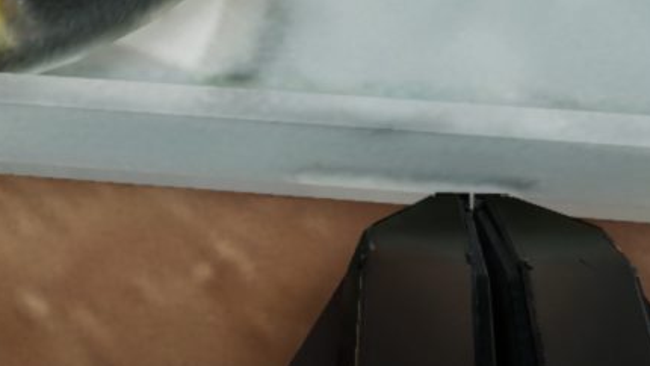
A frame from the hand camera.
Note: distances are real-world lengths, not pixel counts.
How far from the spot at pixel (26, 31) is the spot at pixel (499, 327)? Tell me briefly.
Best guess: 1.9 in.

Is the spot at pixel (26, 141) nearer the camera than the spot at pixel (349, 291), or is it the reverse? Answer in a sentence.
The spot at pixel (349, 291) is the nearer one.

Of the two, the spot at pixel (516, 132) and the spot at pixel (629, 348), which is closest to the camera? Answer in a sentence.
The spot at pixel (629, 348) is closer.

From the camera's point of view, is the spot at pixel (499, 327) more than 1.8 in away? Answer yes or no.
Yes.

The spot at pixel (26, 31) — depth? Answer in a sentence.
The spot at pixel (26, 31) sits about 3.8 in away.

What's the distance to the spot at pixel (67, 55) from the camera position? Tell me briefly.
4.1 in or so.

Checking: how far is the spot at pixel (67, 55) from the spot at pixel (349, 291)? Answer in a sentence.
It's about 1.6 in.

